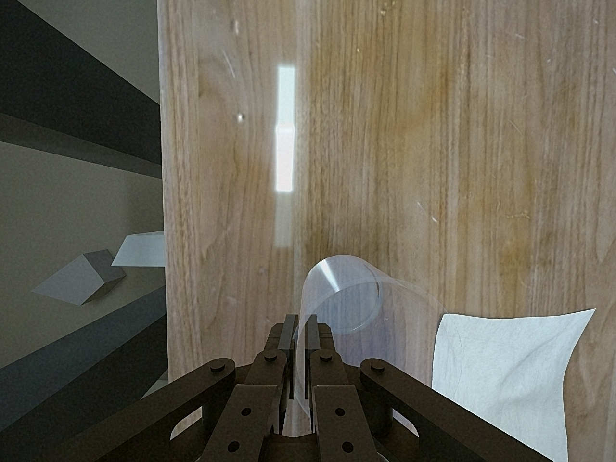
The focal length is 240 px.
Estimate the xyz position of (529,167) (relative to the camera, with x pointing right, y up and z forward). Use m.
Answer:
(0.181, 0.052, 0.193)

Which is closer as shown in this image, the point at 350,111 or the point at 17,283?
the point at 350,111

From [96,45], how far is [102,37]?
45 mm

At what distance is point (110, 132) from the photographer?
417mm

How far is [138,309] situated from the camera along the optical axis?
23.95 inches

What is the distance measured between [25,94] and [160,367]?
563 millimetres

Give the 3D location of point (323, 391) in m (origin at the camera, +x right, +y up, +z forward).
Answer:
(0.004, -0.045, 0.067)

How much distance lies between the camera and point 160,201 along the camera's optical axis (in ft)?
3.468

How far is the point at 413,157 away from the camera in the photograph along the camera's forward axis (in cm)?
19.2

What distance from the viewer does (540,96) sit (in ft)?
0.620

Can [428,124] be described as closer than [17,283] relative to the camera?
Yes

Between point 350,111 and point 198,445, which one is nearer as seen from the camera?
point 198,445

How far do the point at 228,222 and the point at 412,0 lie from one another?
226mm

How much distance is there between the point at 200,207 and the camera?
19.4 cm

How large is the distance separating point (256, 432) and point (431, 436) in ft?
0.152

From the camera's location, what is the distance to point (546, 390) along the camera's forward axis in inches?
7.87

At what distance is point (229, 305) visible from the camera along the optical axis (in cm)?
20.1
